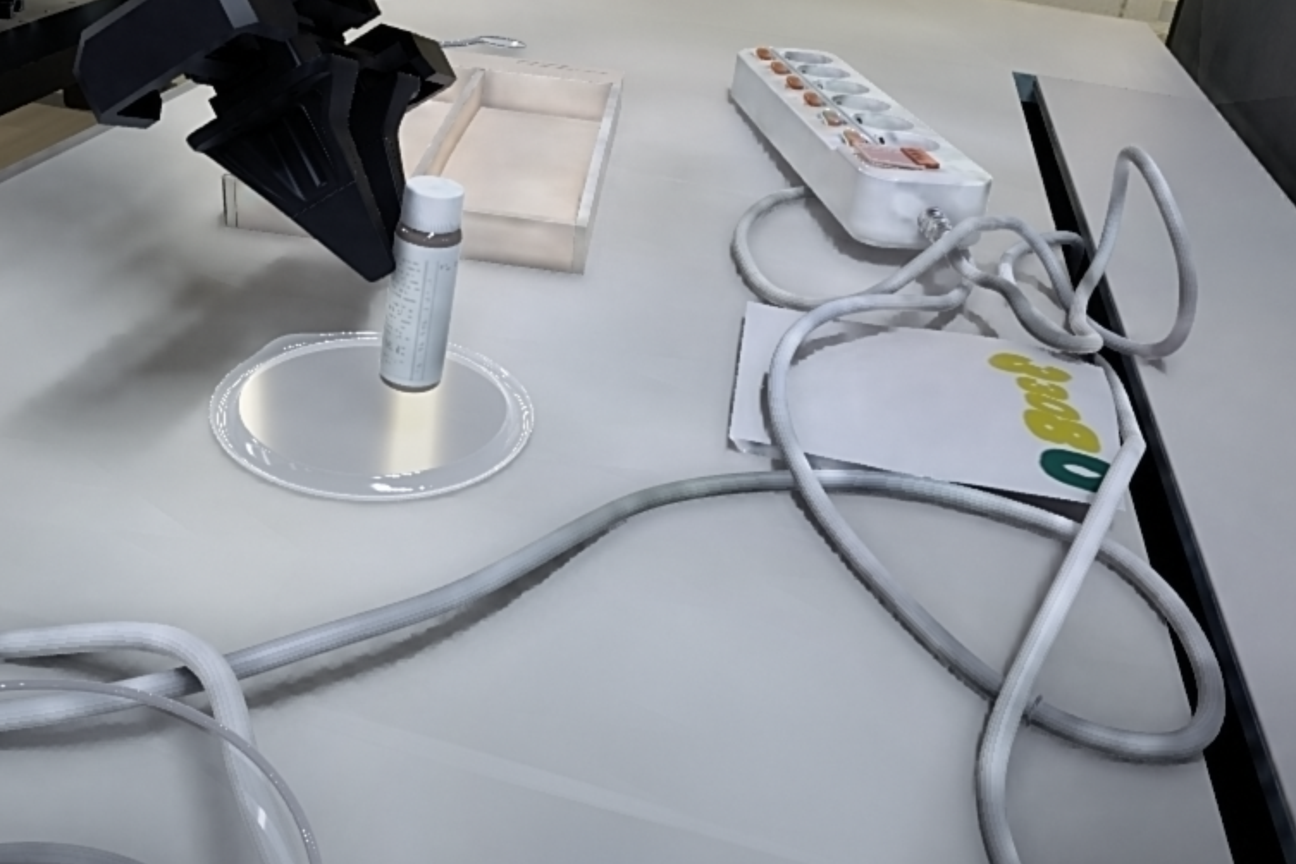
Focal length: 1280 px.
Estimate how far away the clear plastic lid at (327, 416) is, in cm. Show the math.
True span ≈ 12.2 cm
Edges: (209, 416), (533, 416)
Span in the image = 533 − 209 = 324 px
Depth = focal length × true span ÷ span in the image = 1280 × 12.2 ÷ 324 = 48.2 cm
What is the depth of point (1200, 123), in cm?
101.8
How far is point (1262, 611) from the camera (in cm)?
43.3
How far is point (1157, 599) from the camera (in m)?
0.427
